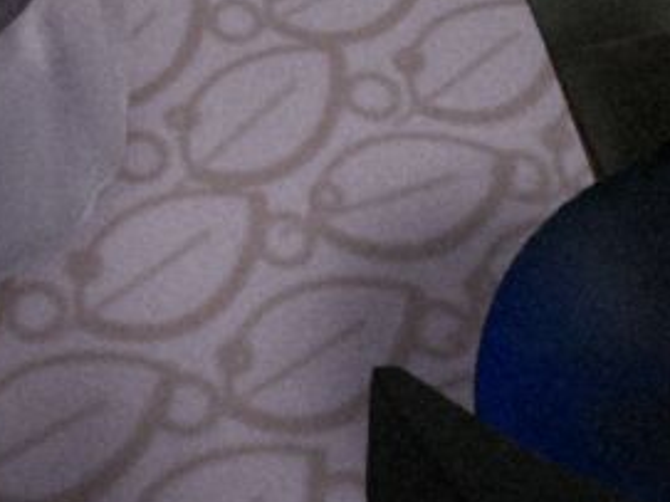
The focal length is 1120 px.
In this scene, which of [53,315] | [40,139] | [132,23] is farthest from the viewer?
[132,23]

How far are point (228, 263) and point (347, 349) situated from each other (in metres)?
0.034

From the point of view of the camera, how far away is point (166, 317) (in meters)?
0.246

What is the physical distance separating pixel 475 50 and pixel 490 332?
0.145 metres

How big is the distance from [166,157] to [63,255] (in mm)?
35

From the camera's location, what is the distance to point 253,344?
0.801 ft

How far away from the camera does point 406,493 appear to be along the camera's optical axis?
78mm

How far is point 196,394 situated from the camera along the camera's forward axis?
0.781 ft

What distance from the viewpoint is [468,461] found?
68mm

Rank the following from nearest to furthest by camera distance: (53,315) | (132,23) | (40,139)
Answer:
1. (40,139)
2. (53,315)
3. (132,23)

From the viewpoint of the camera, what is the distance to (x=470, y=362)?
24.6 cm

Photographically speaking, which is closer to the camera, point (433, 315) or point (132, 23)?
point (433, 315)

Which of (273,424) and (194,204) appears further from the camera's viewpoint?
(194,204)

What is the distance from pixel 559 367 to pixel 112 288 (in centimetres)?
12.5

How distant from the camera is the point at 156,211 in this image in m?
0.259

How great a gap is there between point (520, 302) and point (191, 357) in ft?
0.338

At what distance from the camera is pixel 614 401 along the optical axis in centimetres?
15.3

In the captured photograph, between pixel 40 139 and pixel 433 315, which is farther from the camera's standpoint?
pixel 433 315

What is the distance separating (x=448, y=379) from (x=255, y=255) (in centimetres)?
5.2

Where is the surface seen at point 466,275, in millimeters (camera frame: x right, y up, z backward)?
(30, -6, -255)

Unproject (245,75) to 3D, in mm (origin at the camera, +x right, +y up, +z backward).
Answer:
(-22, 43, -278)

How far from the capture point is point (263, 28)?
28.5cm

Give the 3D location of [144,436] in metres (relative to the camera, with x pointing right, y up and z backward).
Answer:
(-0.040, -0.039, -0.233)
